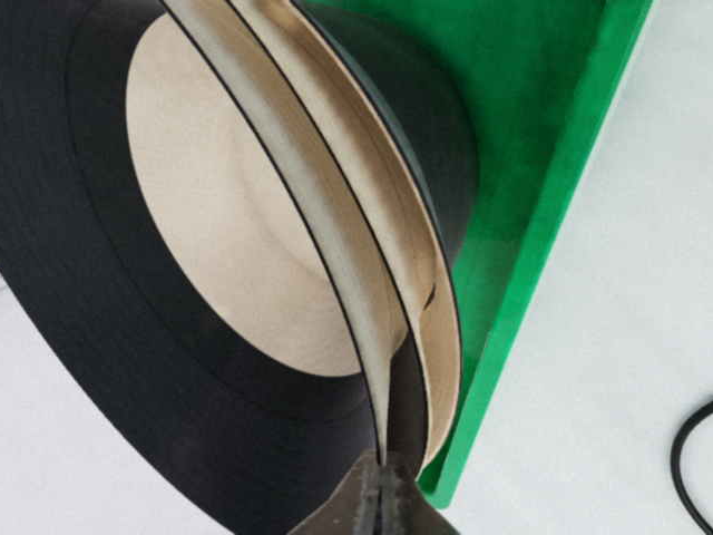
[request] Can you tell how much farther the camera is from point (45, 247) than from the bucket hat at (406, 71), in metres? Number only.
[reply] 0.074
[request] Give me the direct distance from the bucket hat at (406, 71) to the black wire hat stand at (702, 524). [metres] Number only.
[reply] 0.284
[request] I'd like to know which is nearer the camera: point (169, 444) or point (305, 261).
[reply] point (169, 444)
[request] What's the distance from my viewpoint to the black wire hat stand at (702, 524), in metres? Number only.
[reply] 0.273
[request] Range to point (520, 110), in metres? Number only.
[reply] 0.226
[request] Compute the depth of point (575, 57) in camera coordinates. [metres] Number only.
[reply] 0.202
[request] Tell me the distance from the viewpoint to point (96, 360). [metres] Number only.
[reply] 0.281
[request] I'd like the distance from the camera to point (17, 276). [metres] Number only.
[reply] 0.271
